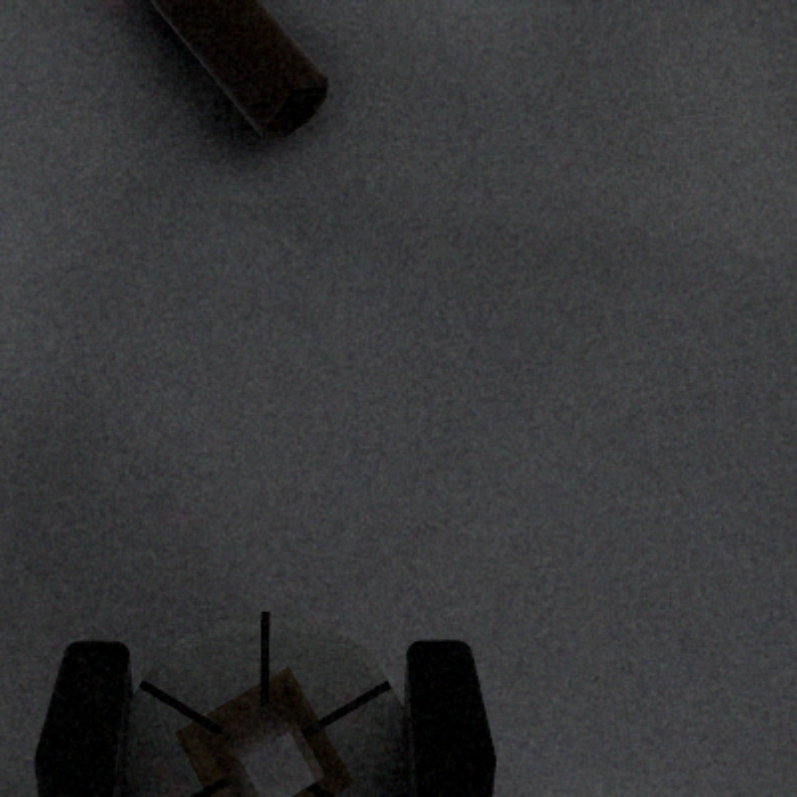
For this frame, decide whether the end effector is aligned with the brown cylinder at pixel (264, 82) to within 2 cm. Return JSON.

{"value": false}

Advance the TCP 10 cm along its approach direction: would it remain short of the brown cylinder at pixel (264, 82)? Return JSON.

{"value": true}

